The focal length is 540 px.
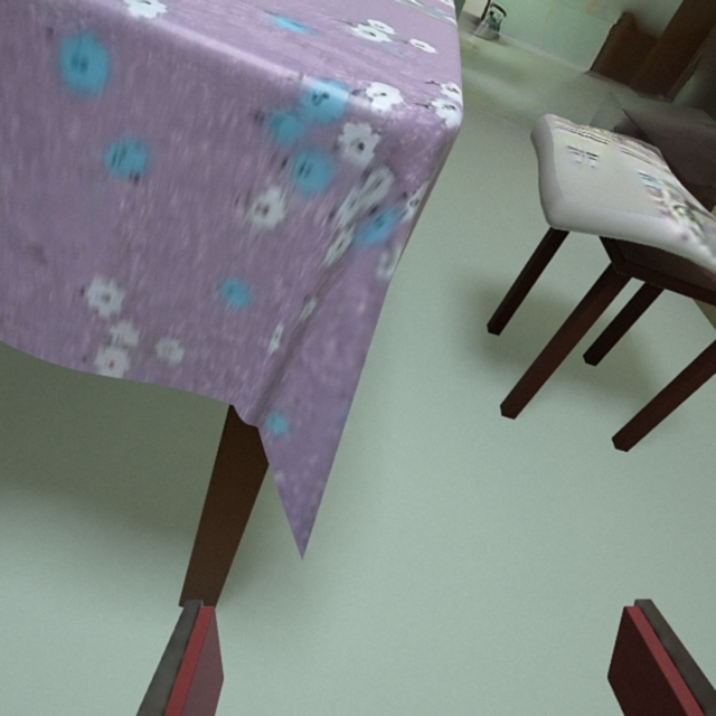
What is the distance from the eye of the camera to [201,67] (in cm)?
25.4

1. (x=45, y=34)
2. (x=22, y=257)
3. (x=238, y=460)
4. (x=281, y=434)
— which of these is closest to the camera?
(x=45, y=34)

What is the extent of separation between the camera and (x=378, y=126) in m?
0.263

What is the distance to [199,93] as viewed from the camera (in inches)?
10.24

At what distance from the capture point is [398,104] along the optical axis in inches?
10.47

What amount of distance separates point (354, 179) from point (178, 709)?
0.239 metres

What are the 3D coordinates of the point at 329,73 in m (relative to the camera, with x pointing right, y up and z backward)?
(-0.014, 0.138, -0.265)

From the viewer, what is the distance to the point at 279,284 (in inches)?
12.52

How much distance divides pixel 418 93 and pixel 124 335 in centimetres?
22.4

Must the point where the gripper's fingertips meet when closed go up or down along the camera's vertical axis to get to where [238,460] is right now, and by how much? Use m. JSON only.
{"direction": "down", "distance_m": 0.030}

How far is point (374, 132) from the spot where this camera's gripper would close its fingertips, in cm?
22.4

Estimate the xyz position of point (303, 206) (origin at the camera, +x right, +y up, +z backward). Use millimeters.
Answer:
(-29, 81, -289)

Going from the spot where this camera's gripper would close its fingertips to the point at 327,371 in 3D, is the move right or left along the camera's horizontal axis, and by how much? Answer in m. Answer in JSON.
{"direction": "left", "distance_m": 0.033}

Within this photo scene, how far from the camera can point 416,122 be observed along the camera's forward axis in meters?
0.267

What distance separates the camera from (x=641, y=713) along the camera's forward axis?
0.115m

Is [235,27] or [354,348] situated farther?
[354,348]

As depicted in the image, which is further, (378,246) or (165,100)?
(378,246)

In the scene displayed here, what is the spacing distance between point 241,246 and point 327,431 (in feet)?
0.445

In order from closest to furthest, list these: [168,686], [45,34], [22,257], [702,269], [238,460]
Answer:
[168,686]
[45,34]
[22,257]
[238,460]
[702,269]

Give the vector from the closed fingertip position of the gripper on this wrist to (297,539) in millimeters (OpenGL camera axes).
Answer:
(-60, -73, -289)

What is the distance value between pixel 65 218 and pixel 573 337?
97.9cm

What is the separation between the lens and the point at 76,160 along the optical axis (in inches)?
11.08

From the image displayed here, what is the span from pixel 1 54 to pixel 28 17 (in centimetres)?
2.4

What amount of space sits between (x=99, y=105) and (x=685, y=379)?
121.3 cm

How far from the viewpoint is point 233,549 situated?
62.7 cm

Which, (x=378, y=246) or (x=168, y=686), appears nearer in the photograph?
(x=168, y=686)

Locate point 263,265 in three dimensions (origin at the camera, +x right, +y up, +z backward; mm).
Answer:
(-54, 53, -312)
